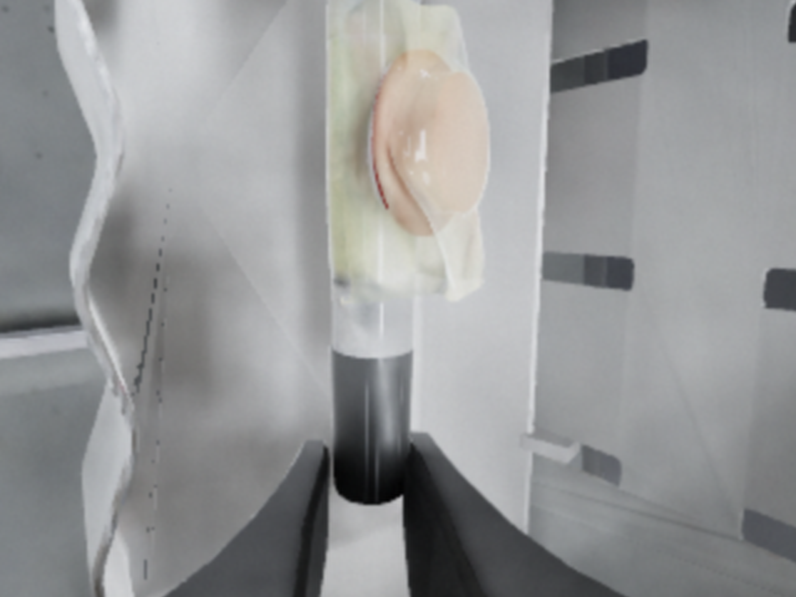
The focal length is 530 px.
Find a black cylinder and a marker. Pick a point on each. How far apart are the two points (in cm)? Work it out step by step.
Black cylinder: pixel (359, 431), depth: about 9.8 cm
Marker: pixel (386, 135), depth: about 7.4 cm
Offset across the image: about 4.8 cm
Depth offset = 9.8 - 7.4 = 2.4 cm
Distance = sqrt(offset across the image^2 + depth offset^2) = sqrt(4.8^2 + 2.4^2) = 5.4 cm
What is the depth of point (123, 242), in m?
0.103
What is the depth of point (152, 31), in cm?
10.2
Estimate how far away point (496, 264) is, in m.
0.125
